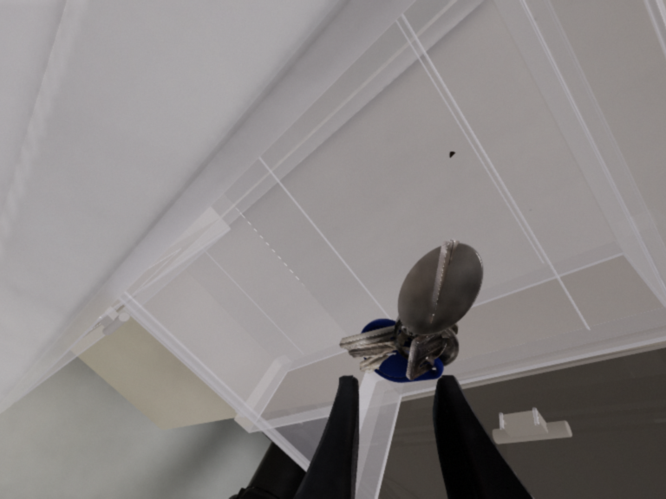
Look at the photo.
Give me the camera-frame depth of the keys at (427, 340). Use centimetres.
12.0
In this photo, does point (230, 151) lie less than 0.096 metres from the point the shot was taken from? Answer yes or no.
Yes.
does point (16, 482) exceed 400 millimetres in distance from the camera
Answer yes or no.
Yes.
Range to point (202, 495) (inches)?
33.0
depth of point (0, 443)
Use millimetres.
654
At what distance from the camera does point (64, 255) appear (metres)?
0.061
